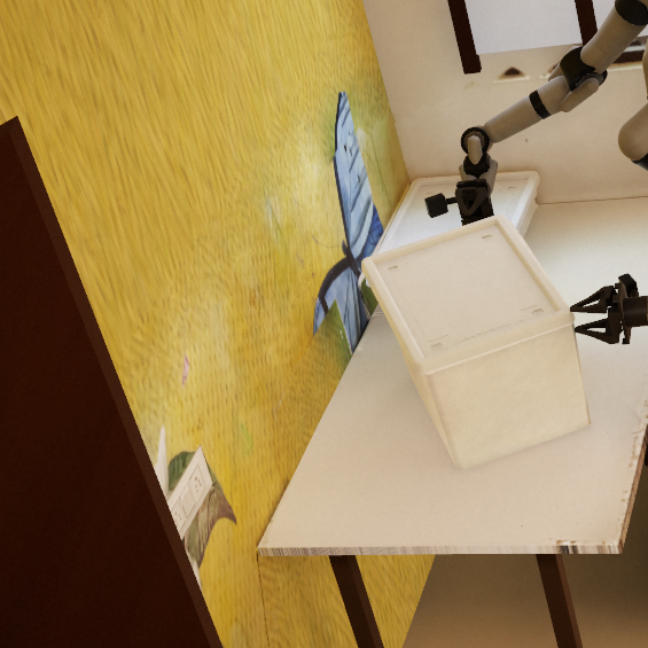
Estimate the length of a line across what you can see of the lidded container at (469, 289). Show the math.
Real span ≈ 32.1 cm
Edges: (386, 318), (540, 266)
Span in pixels = √((540 - 386)² + (318 - 266)²) = 163 px
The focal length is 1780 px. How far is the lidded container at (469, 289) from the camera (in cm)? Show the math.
Distance from the camera = focal length · real span / span in pixels = 1780 · 32.1 / 163 = 350.5 cm
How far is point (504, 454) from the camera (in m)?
3.502
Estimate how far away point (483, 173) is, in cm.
384.2
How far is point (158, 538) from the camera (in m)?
2.094
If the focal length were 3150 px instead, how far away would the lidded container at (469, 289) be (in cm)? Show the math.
Distance from the camera = focal length · real span / span in pixels = 3150 · 32.1 / 163 = 620.3 cm
